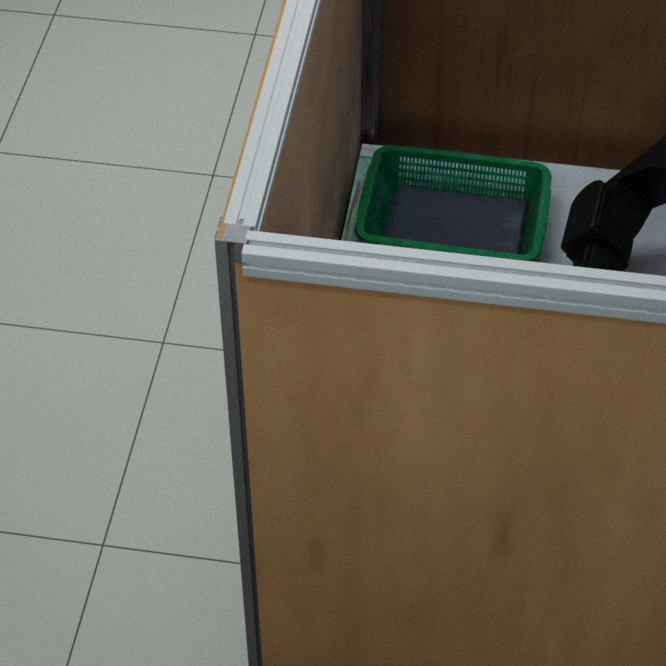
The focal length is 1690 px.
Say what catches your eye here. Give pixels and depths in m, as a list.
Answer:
- green plastic basket (368, 226): 3.211 m

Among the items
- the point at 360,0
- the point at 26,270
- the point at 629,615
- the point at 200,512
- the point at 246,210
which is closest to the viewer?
the point at 246,210

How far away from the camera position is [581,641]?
2.520 metres

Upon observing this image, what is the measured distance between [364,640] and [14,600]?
126.2 centimetres

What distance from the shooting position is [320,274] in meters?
2.007

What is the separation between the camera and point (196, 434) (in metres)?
3.940

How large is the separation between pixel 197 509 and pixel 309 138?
4.372 feet

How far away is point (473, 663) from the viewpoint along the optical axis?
2.618 meters

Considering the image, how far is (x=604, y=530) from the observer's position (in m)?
2.306

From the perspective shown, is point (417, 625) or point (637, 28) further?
point (637, 28)

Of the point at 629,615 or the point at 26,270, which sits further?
the point at 26,270

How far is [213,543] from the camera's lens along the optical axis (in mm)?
3736

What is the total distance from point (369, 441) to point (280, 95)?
0.469 m

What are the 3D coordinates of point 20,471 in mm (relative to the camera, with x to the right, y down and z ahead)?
(-715, 316, 3871)

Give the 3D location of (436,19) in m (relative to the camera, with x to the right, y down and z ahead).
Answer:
(0.200, -0.607, 3.282)

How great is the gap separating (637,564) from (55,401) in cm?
198.2

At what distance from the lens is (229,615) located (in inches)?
142.33

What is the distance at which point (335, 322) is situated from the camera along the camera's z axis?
2.077 m
